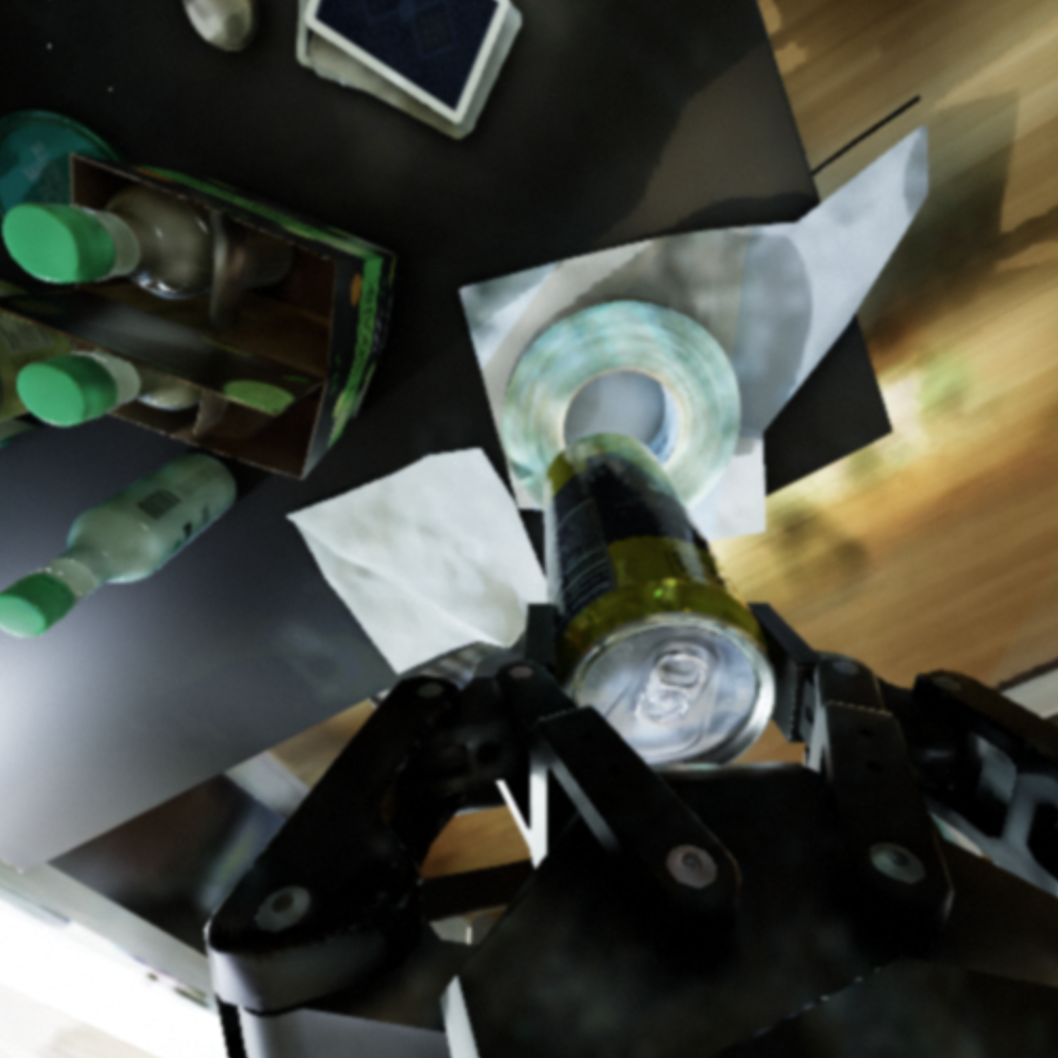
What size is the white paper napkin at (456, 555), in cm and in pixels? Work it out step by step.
Actual size ≈ 16.1 cm
Edge pixels: (345, 602), (523, 527)
Size in the image = sqrt((523 - 345)^2 + (602 - 527)^2) = 193 px
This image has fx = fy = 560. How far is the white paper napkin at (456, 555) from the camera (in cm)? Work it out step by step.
Depth = focal length * actual size / size in the image = 560 * 16.1 / 193 = 46.7 cm
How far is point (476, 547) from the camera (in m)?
0.440
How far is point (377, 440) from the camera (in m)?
0.402
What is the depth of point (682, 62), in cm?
31.5
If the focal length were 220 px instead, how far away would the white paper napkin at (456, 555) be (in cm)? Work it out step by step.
Depth = focal length * actual size / size in the image = 220 * 16.1 / 193 = 18.4 cm
